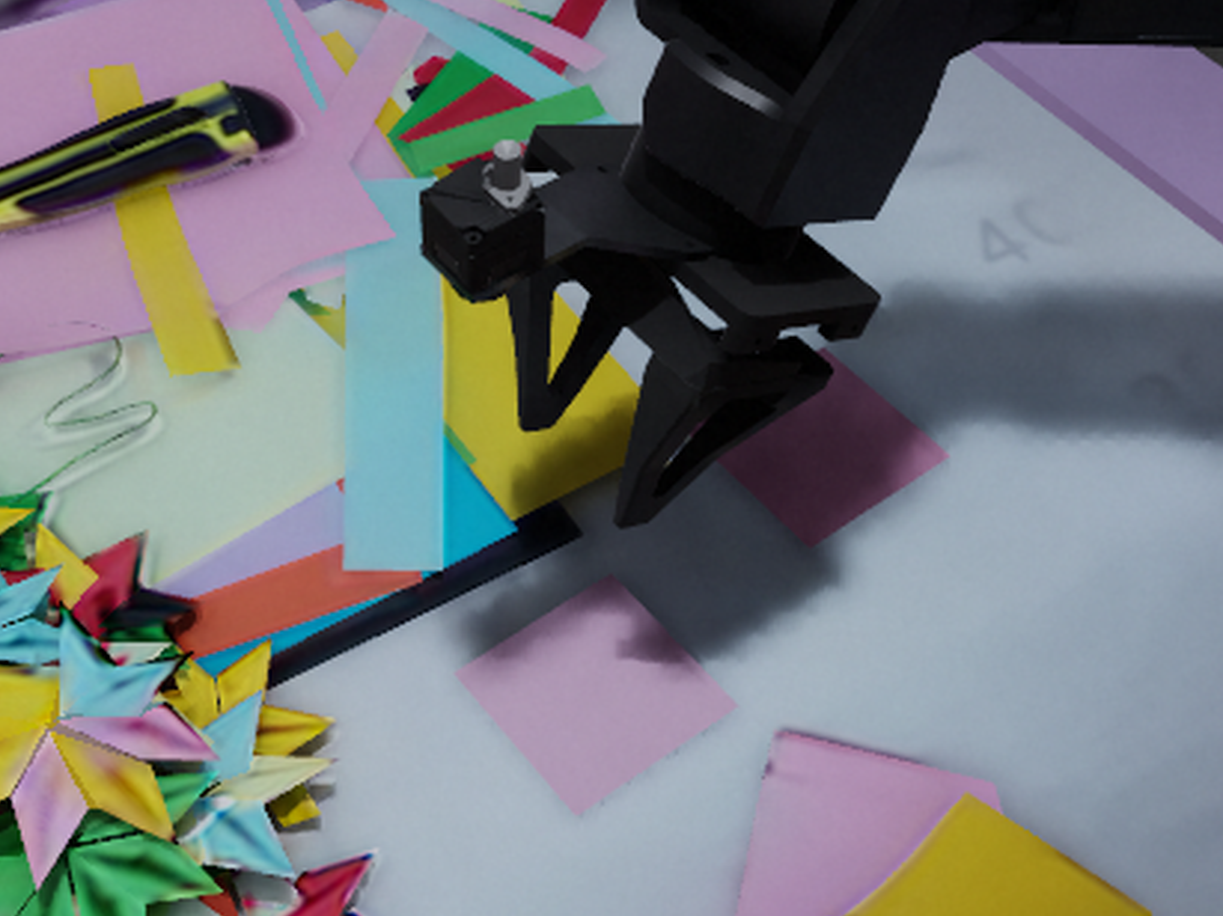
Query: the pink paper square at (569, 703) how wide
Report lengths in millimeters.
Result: 71mm
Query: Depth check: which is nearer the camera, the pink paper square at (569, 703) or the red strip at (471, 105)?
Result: the pink paper square
